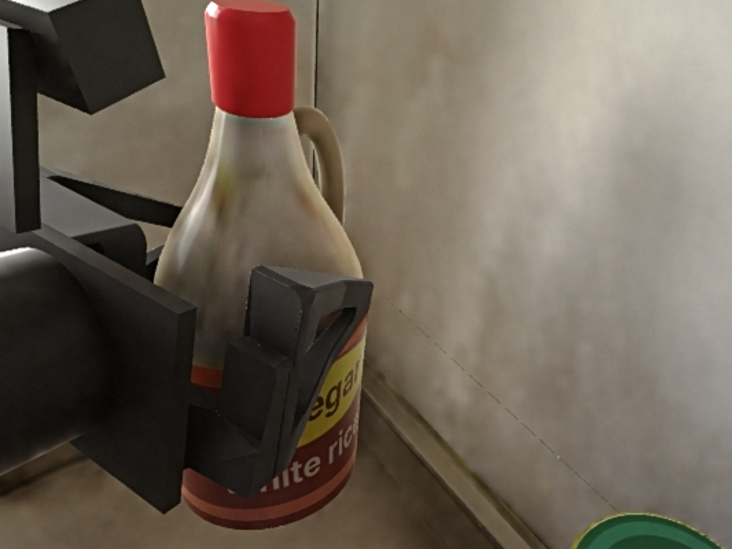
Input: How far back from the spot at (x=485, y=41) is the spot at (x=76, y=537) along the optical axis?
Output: About 4.5 inches further away.
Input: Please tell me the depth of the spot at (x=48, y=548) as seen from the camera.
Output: Its depth is about 14.6 inches.
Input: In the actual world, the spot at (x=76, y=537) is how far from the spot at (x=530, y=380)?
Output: That's roughly 11.0 inches.
